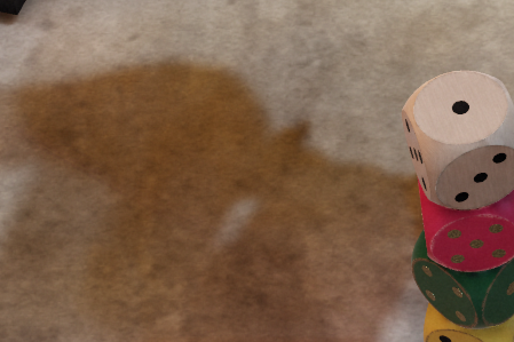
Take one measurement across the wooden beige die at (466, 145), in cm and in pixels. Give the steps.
Actual size ≈ 6.7 cm
Edge pixels: (445, 73), (485, 205)
Apparent size = sqrt((485 - 445)^2 + (205 - 73)^2) = 138 px
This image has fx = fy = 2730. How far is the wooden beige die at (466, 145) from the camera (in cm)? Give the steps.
Depth = focal length * actual size / apparent size = 2730 * 6.7 / 138 = 132.5 cm
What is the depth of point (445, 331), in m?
1.41
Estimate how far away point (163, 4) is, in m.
1.64
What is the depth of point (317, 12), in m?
1.63
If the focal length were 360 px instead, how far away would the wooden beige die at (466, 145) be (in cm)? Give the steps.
Depth = focal length * actual size / apparent size = 360 * 6.7 / 138 = 17.5 cm
